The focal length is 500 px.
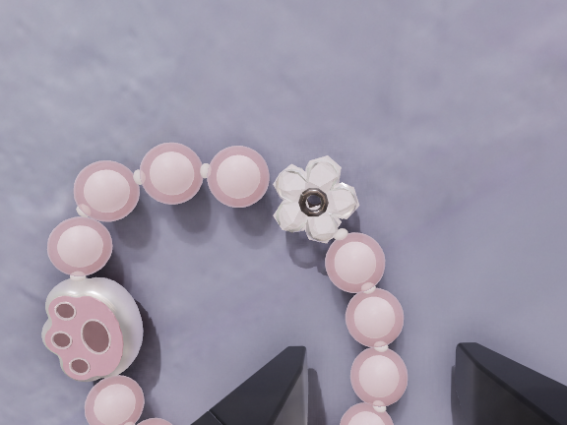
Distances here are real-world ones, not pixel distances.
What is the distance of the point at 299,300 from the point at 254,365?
0.020m

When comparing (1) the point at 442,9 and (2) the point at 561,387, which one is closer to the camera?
(2) the point at 561,387

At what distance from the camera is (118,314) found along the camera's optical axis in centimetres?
10.6

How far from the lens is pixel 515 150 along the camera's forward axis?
4.04 inches

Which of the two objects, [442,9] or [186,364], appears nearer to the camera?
[442,9]

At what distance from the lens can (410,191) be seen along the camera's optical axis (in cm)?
10.6

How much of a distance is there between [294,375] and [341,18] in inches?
2.76

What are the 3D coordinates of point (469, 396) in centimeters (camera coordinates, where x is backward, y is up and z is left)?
(-9.4, -3.6, -3.6)

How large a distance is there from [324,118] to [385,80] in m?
0.015

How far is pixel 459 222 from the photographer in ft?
0.350

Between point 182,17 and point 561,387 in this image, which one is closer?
point 561,387

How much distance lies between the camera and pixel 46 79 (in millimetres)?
109

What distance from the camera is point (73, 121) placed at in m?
0.110

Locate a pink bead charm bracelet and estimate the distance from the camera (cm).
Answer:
(104,329), 10.7 cm

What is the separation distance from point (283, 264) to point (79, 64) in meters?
0.061

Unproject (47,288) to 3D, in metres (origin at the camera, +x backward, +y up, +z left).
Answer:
(-0.119, -0.018, 0.054)

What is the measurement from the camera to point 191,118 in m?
0.108

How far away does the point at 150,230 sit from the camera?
0.373 ft
